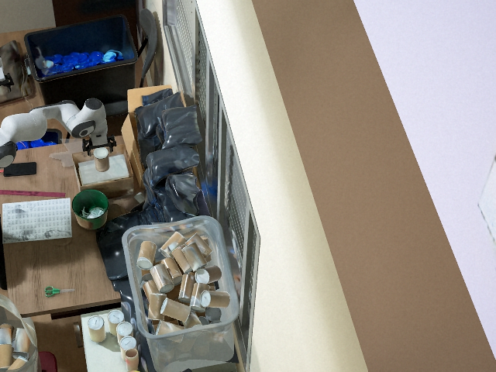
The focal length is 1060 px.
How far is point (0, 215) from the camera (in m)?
4.66
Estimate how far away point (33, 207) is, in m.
4.69
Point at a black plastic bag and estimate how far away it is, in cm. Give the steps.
Location: (184, 186)
Edges: (170, 197), (199, 191)
Span in pixels = √((199 − 170)² + (197 − 191)²) = 30 px
Physical span ≈ 12.3 cm
Depth = focal length × physical span / span in pixels = 1060 × 12.3 / 30 = 434.6 cm
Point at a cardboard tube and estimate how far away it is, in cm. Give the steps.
Location: (149, 257)
Edges: (143, 269), (149, 241)
Span in pixels = √((149 − 143)² + (269 − 241)²) = 29 px
Physical span ≈ 11.7 cm
Depth = focal length × physical span / span in pixels = 1060 × 11.7 / 29 = 427.7 cm
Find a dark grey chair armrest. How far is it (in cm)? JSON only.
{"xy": [146, 25], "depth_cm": 548.9}
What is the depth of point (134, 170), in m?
4.83
